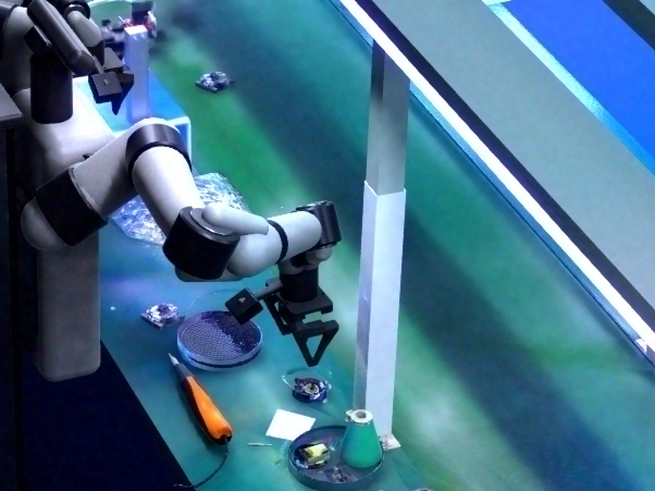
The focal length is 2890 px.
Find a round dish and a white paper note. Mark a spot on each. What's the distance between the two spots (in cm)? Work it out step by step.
Round dish: at (236, 343), depth ≈ 440.6 cm
White paper note: at (292, 427), depth ≈ 425.5 cm
Difference across the image ≈ 15.0 cm
Depth difference = 440.6 - 425.5 = 15.1 cm
Distance = √(difference across the image² + depth difference²) = √(15.0² + 15.1²) = 21.3 cm
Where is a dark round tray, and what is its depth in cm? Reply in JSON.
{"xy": [342, 476], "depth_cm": 414.0}
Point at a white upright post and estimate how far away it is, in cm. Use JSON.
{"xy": [387, 243], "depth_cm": 405.2}
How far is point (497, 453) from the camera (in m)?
4.222
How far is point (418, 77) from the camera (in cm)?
350.2
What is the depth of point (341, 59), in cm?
519.1
